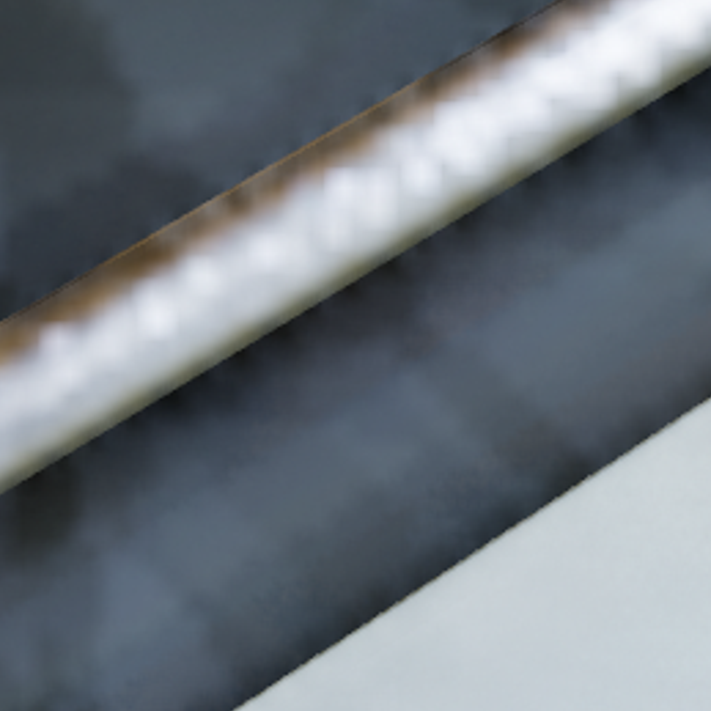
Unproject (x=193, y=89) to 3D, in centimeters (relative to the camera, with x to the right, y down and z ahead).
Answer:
(-2.1, -3.5, 28.3)

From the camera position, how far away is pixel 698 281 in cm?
26.1

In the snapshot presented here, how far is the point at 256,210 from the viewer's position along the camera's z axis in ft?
0.741

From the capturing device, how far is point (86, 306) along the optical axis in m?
0.219

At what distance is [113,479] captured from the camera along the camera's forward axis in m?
0.248

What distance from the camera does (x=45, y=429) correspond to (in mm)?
217

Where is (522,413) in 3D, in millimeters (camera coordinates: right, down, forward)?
(20, 7, 251)

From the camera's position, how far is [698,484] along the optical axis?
219 millimetres

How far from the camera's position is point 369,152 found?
0.230 meters

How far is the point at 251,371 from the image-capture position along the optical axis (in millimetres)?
256

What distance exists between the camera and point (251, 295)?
0.736 ft

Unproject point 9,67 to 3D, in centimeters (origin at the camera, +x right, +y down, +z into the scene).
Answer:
(-4.6, -3.8, 28.6)
